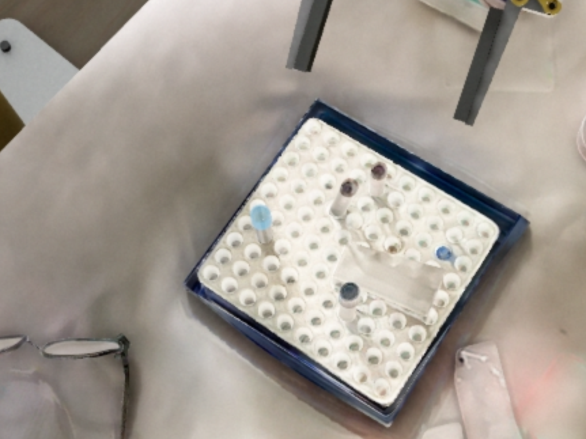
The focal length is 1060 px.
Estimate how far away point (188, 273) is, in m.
0.797
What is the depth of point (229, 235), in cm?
78.5
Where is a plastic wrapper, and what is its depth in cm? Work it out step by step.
Position in the image: (494, 419)
Edge pixels: (465, 428), (513, 413)
Apparent span = √((513 - 465)² + (428 - 413)²) = 50 px
Physical span ≈ 3.5 cm
Depth = focal length × physical span / apparent span = 1060 × 3.5 / 50 = 74.2 cm
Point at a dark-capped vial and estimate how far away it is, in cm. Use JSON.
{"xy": [350, 188], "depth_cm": 73.9}
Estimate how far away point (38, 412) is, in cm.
77.2
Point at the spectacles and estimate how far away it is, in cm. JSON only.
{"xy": [59, 347], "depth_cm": 76.2}
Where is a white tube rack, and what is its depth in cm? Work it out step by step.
Position in the image: (276, 296)
Edge pixels: (251, 195), (445, 318)
Apparent span = √((445 - 251)² + (318 - 195)²) = 230 px
Physical span ≈ 16.7 cm
Depth = focal length × physical span / apparent span = 1060 × 16.7 / 230 = 77.0 cm
